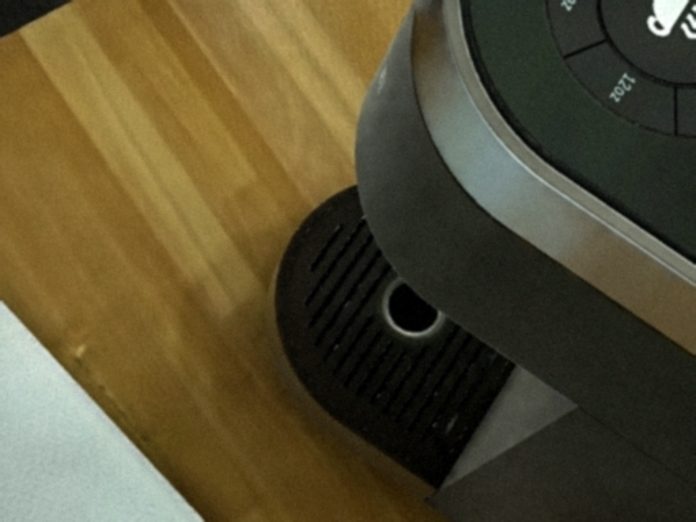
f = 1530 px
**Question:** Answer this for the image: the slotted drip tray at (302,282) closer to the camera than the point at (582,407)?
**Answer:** nope

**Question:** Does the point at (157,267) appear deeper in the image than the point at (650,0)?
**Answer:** yep

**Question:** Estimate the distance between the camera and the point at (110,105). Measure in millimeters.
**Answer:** 680 mm

